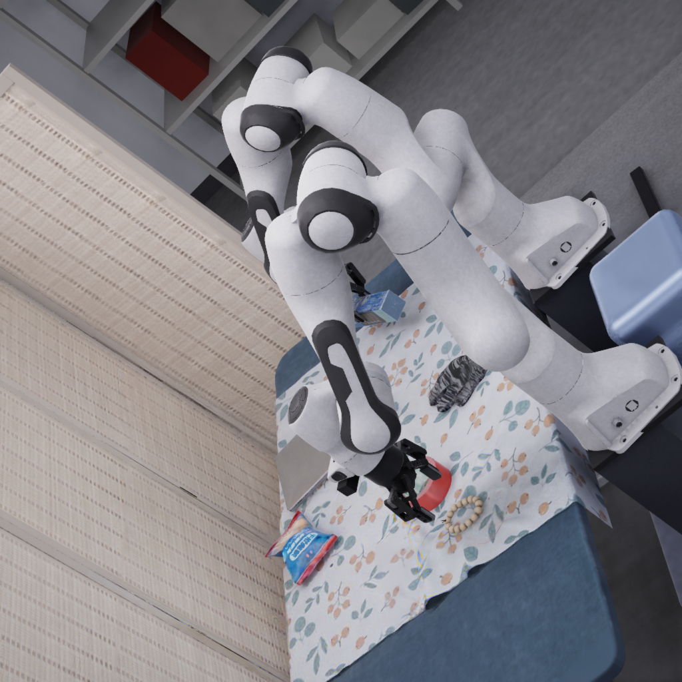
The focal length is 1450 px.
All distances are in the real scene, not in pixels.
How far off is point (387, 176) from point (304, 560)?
1.031 metres

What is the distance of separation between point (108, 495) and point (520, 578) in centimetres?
98.3

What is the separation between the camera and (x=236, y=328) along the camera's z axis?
11.880ft

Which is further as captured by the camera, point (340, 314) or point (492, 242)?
point (492, 242)

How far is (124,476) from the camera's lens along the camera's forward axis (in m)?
3.165

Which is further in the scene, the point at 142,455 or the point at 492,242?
the point at 142,455

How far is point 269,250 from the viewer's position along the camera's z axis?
2.266m

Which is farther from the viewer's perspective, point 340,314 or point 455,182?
point 455,182

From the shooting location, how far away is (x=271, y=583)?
3.303 metres

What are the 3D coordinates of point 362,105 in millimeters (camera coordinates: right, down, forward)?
(39, -428, 2640)

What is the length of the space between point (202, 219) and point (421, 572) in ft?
3.688

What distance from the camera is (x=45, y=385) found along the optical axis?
10.611 feet

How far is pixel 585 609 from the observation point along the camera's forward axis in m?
2.317

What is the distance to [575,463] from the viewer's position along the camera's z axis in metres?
2.589

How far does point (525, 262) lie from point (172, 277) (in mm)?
1028

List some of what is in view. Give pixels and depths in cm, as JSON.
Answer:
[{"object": "wooden bead bracelet", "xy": [447, 519], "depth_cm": 269.7}, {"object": "blue cookie box", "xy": [377, 304], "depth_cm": 312.8}, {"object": "black bar", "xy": [645, 190], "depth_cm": 411.3}]

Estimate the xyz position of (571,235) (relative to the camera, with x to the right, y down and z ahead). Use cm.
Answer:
(44.9, -20.5, 282.1)

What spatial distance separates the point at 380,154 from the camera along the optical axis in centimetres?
268.2
